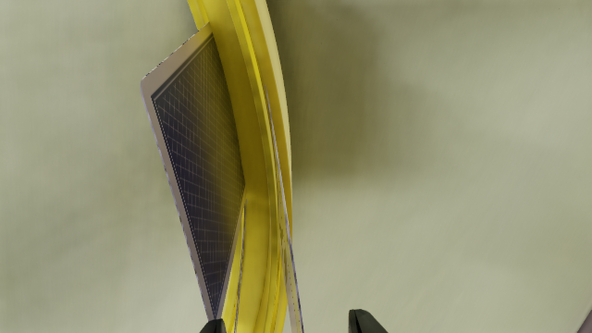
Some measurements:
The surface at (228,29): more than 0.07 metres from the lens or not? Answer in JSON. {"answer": true}
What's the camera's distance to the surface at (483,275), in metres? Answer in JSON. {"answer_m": 0.224}
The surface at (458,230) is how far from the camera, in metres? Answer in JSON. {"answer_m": 0.212}
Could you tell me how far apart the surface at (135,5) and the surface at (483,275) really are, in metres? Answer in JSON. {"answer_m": 0.197}
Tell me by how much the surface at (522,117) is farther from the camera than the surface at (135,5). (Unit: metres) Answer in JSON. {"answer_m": 0.026}
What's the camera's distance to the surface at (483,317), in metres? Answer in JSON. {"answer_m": 0.237}
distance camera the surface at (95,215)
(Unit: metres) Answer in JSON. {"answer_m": 0.200}
